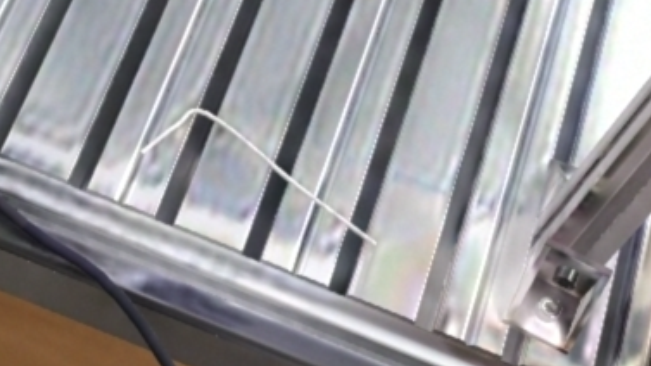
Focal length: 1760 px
<question>From where this photo was taken, how far away is the spot at pixel <455, 154>? Report lengths in mm. Leave out the unit.</question>
<answer>804</answer>
<question>From this vantage point, how far off is the spot at pixel <126, 121>? Report lengths in mm. Leave out the unit.</question>
<answer>764</answer>
<question>please estimate depth for the spot at pixel <508, 240>
Report lengths in mm. Leave out the unit.</question>
<answer>789</answer>
<question>I want to know how far the spot at pixel <339, 183> is from the camera. Report lengths in mm. Leave out the unit.</question>
<answer>779</answer>
<question>How far back from the lens is the spot at pixel <299, 166>? Report lengths in mm. Leave out the unit.</question>
<answer>778</answer>
<question>Estimate how far from the lens the spot at pixel <287, 100> is. Report lengths in mm. Leave out the unit.</question>
<answer>794</answer>
<question>What distance separates the spot at pixel <455, 154> from the spot at pixel <299, 166>? Report lengths in mm. Leave out the unit.</question>
<answer>76</answer>
